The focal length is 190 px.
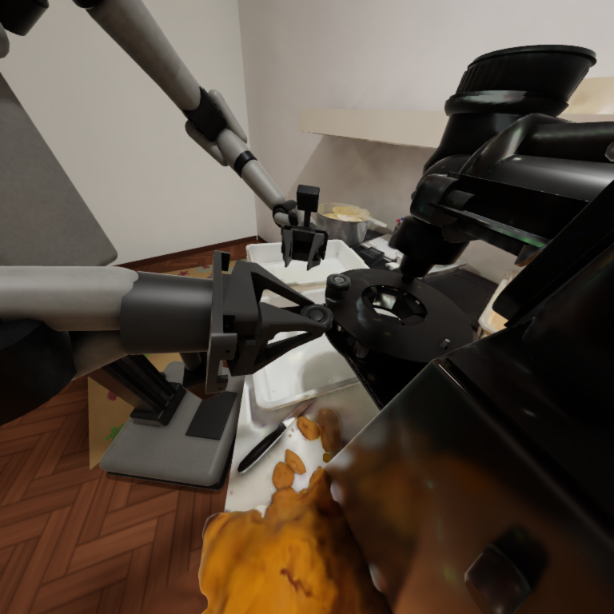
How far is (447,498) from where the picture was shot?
10.1cm

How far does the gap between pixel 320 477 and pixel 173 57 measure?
0.797 metres

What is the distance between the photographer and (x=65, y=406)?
1.002 meters

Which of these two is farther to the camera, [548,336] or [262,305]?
[262,305]

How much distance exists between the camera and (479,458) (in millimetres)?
81

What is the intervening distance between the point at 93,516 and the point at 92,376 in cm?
65.2

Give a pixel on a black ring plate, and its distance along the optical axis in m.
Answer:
(430, 339), 0.227 m

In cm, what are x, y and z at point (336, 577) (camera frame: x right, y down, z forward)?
(3.3, 30.9, 21.5)

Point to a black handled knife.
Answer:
(271, 437)

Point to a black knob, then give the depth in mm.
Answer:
(336, 279), 266 mm

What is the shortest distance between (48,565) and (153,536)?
1.056 feet

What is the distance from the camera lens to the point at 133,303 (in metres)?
0.108

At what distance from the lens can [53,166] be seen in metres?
0.299

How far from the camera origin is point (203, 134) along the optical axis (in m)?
0.444

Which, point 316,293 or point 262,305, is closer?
point 262,305

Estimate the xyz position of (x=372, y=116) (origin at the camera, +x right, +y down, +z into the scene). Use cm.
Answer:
(27.1, -79.4, 78.5)

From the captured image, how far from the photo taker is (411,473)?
0.124 meters

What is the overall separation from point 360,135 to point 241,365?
110.3cm

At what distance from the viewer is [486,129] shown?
0.132 meters

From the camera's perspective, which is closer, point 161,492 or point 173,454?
point 173,454
